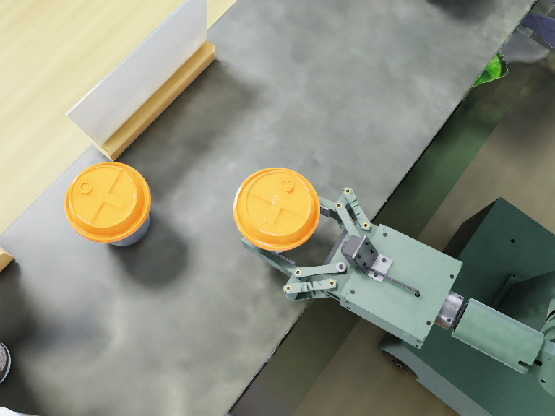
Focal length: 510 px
Camera-to-white sign at 106,107 range? Measure in meters. Number only. 0.588
Camera-to-spot at 517,21 range? Measure in meters. Number only. 0.783
Camera-to-spot at 306,171 range? Measure in meters. Number only. 0.685
Camera-to-spot at 485,397 range? Measure in meters. Number only. 1.345
Camera-to-spot at 100,141 range? Measure in meters. Number only. 0.636
